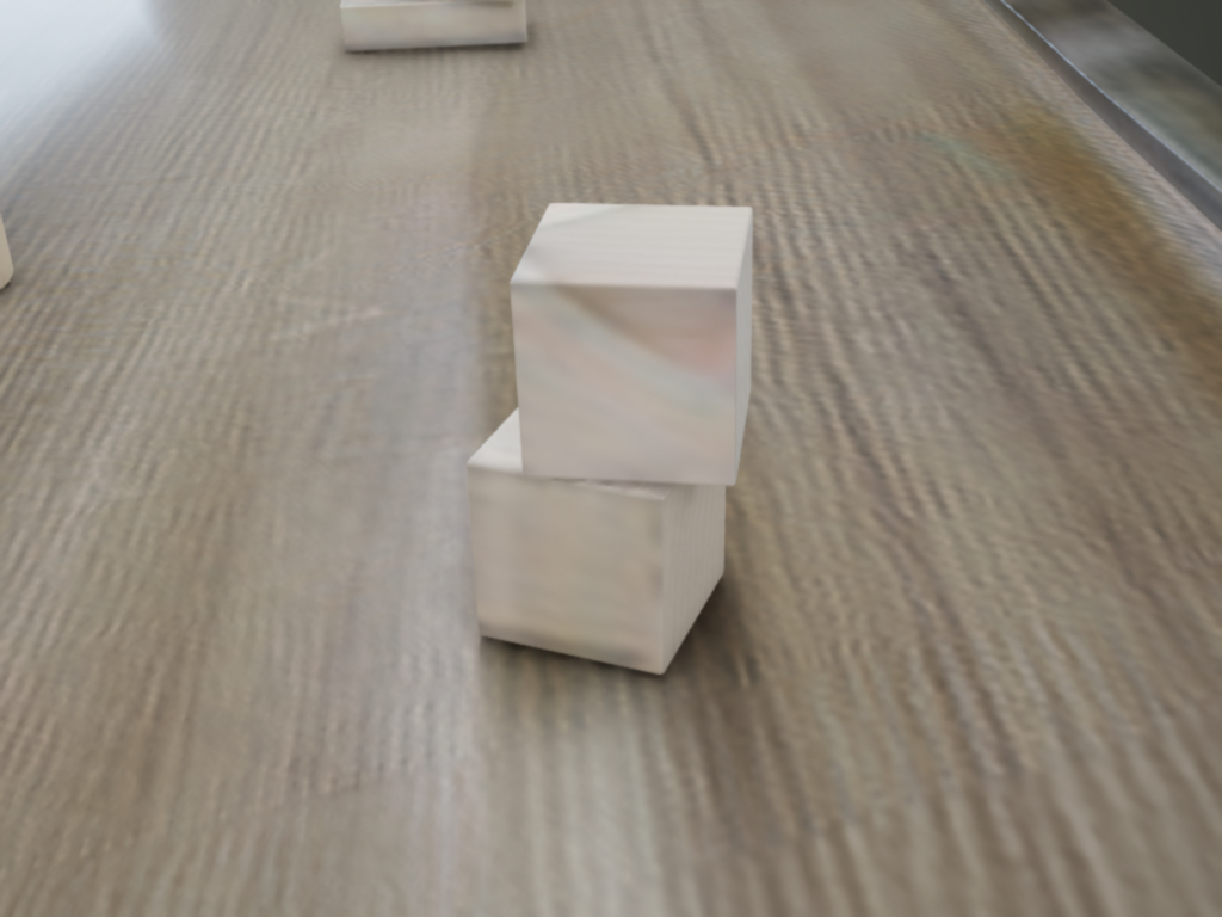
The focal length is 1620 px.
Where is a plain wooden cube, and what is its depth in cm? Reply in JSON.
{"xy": [679, 315], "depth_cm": 20.9}
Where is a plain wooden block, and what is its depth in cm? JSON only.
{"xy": [580, 547], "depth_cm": 22.9}
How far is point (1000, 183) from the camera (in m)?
0.407
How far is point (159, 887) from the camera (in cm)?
20.2
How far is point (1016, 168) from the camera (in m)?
0.415
